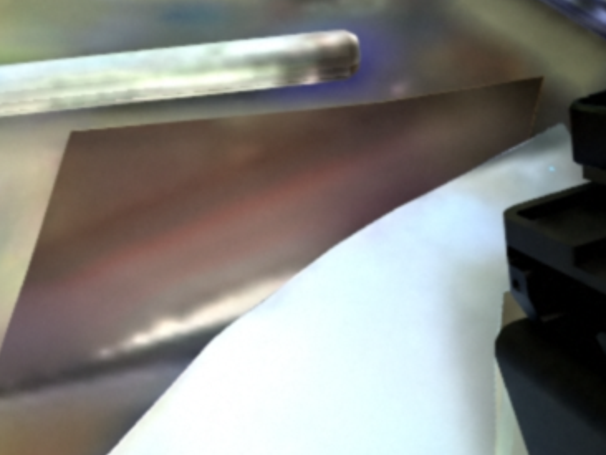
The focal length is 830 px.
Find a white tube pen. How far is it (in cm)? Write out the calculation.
Position in the image: (62, 93)
Opposite edges: (160, 48), (165, 99)
Size in pixels = sqrt((165 - 160)^2 + (99 - 48)^2) = 51 px
Real size ≈ 1.4 cm
Depth = focal length * real size / size in pixels = 830 * 1.4 / 51 = 22.8 cm
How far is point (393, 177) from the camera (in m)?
0.23
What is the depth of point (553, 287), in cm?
14.1
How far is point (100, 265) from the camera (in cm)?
22.3
